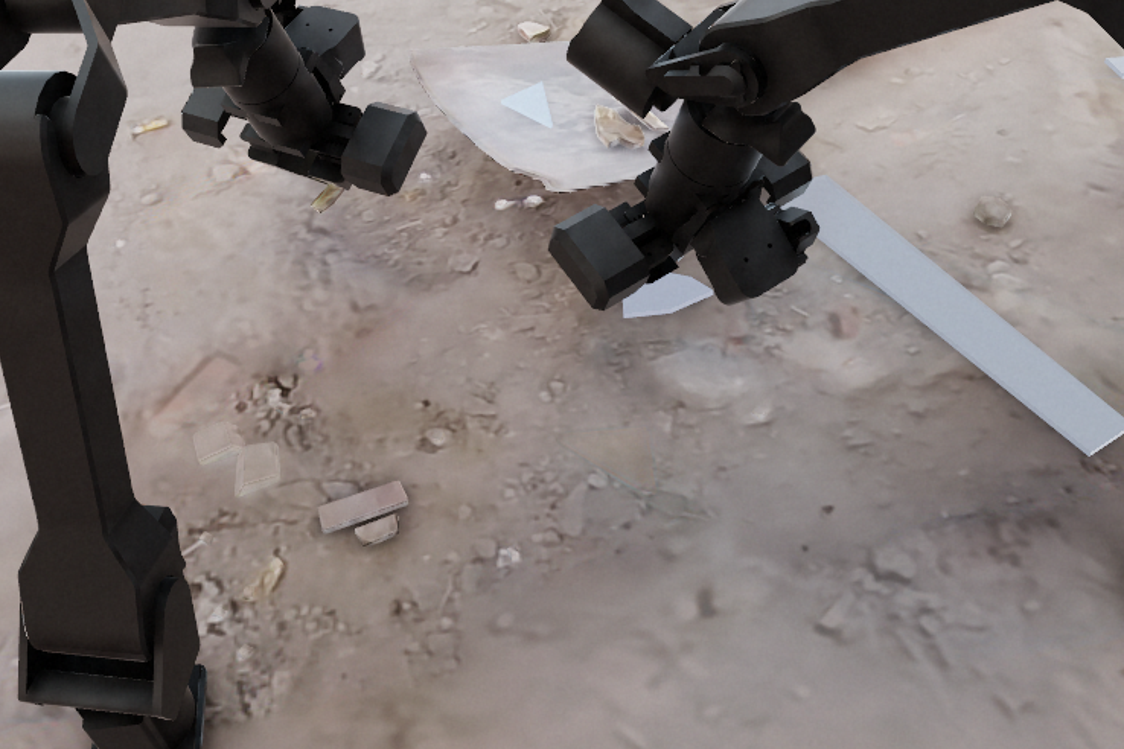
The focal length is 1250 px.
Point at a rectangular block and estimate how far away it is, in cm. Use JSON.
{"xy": [383, 498], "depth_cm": 84.1}
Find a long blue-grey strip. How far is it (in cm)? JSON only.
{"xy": [833, 213], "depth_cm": 97.9}
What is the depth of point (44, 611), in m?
0.654
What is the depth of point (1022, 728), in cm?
69.8
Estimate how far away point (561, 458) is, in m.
0.856
